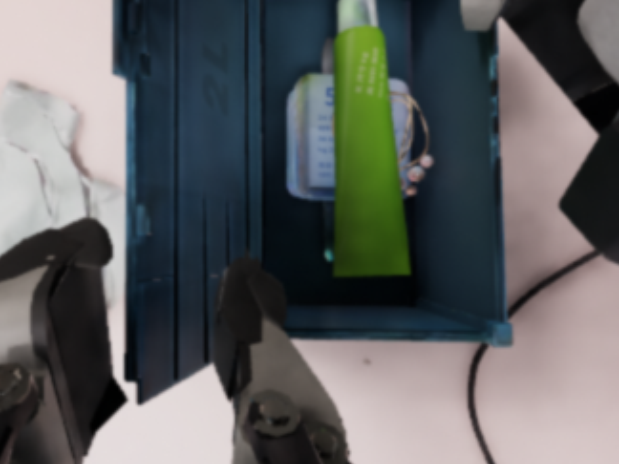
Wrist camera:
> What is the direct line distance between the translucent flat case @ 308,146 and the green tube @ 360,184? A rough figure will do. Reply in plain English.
Roughly 3 cm.
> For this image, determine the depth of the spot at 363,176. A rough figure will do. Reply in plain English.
Looks like 26 cm.
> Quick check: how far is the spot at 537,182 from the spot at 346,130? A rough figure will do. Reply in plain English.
It's about 14 cm.
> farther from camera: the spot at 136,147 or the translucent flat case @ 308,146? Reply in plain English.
It's the translucent flat case @ 308,146.
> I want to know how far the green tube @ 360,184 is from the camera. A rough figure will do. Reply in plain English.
I'd say 26 cm.
